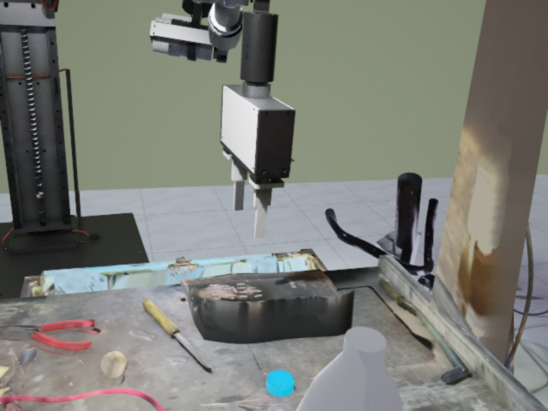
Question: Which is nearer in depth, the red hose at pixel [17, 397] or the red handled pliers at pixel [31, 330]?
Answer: Pretty sure it's the red hose.

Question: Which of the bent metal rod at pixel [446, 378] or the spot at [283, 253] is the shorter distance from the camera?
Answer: The bent metal rod at pixel [446, 378] is in front.

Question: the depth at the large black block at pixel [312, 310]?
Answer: Close to 67 cm.

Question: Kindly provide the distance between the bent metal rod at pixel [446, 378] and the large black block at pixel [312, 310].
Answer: About 17 cm apart.

